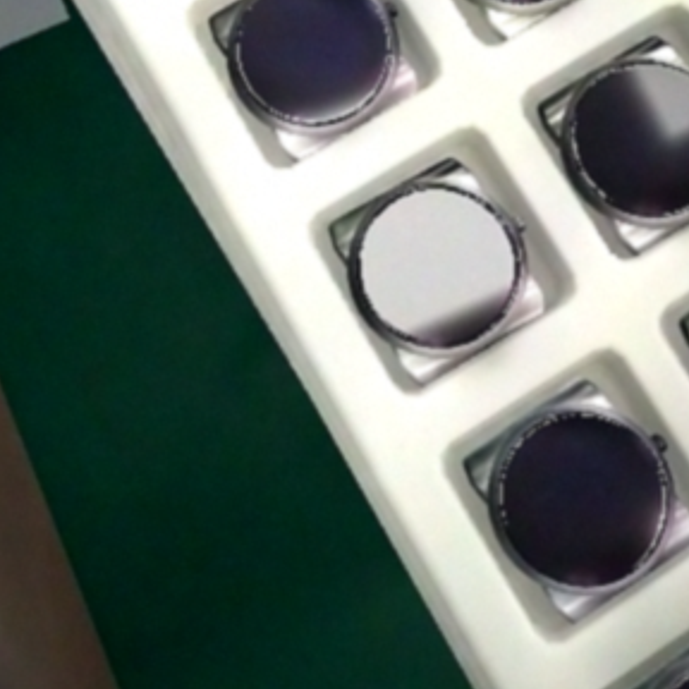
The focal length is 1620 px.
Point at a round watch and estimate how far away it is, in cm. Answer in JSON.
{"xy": [613, 513], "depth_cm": 42.6}
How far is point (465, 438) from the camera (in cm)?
44.1
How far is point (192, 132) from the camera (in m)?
0.453
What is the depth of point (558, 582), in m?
0.422
